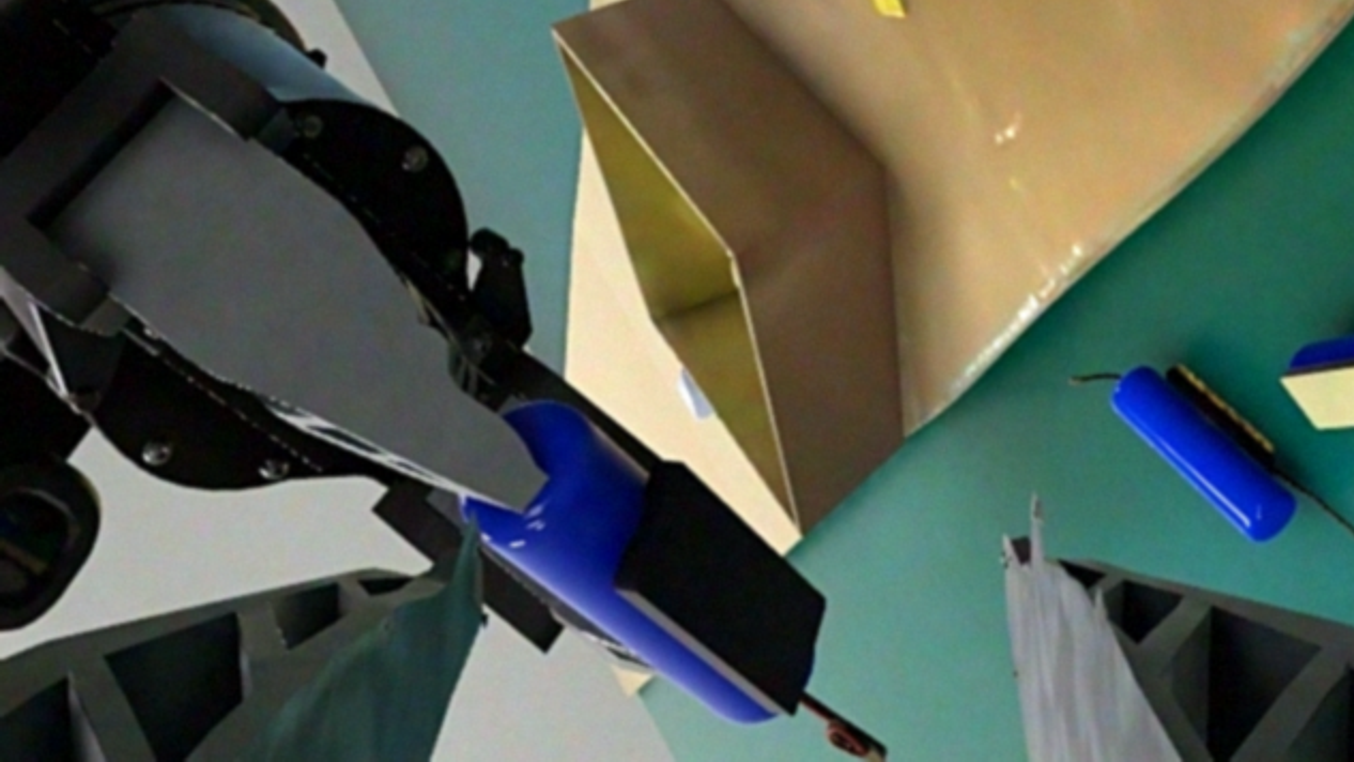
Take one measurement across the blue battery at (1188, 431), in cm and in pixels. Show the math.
Physical size ≈ 6.5 cm
Opposite edges: (1125, 376), (1290, 519)
Size in pixels = √((1290 - 1125)² + (519 - 376)²) = 218 px
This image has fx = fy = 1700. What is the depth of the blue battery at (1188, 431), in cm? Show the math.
Distance = focal length × physical size / size in pixels = 1700 × 6.5 / 218 = 50.7 cm
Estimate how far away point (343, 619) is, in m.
0.099
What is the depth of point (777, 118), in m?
0.633
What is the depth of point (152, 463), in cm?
26.4
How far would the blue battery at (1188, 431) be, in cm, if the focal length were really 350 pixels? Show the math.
Distance = focal length × physical size / size in pixels = 350 × 6.5 / 218 = 10.4 cm
